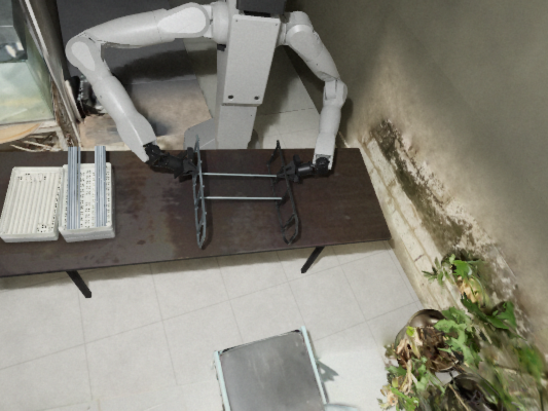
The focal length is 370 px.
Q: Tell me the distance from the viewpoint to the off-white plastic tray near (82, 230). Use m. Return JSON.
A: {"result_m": 1.46}
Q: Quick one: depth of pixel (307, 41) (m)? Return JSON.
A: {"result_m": 1.57}
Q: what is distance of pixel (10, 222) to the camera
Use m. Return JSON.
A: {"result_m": 1.45}
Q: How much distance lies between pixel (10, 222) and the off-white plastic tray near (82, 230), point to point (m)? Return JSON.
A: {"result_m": 0.27}
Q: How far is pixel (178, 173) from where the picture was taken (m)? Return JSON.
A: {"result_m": 1.55}
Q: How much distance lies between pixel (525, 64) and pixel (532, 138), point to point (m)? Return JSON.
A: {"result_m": 0.31}
